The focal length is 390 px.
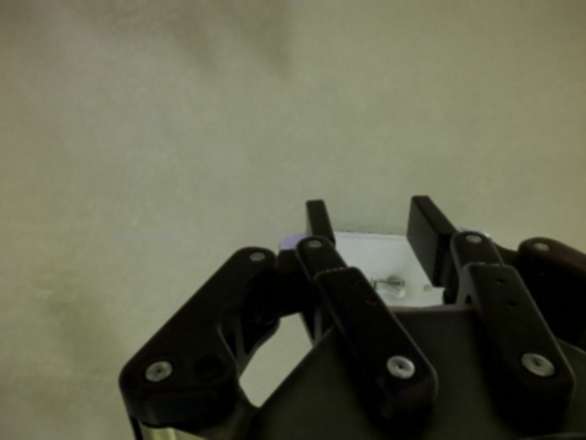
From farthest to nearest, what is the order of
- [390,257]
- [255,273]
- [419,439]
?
[390,257], [255,273], [419,439]

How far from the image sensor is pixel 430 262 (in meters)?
0.144

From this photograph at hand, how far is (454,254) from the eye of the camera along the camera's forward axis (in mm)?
121

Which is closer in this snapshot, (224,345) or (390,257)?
(224,345)

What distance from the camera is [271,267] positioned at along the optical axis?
0.379 ft

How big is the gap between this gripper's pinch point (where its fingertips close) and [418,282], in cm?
14.9

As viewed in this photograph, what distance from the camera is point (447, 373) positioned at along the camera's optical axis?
8.1cm

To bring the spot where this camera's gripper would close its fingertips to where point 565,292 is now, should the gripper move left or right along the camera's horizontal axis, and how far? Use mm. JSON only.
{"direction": "right", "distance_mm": 51}

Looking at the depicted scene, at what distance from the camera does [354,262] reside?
297mm

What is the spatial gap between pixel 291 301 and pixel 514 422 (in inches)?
2.60

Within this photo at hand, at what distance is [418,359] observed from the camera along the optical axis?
0.074 m

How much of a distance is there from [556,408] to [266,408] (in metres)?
0.051

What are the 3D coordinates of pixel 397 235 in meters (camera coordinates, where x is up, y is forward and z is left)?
(-0.012, 0.290, -0.077)

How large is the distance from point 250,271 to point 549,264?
8.6cm

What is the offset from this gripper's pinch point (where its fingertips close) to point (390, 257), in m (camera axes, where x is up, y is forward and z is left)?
(-0.029, 0.121, -0.041)

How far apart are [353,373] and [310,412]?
0.013 m

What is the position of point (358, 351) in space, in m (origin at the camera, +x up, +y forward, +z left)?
(-0.026, 0.078, -0.013)

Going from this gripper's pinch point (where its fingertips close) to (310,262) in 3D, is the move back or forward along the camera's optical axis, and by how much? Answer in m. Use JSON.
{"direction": "back", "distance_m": 0.057}

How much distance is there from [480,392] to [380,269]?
22.3cm

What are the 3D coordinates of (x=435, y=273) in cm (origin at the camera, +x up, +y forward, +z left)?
(-1.9, 14.0, -5.1)

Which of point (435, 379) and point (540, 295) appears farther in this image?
point (540, 295)

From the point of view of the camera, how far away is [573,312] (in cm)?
11.8

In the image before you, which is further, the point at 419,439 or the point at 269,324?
the point at 269,324

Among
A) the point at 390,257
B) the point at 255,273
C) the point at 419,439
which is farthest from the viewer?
the point at 390,257

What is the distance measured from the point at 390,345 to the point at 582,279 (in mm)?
66

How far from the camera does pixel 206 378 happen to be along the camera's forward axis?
7.7 cm

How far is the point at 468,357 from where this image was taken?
0.084 meters
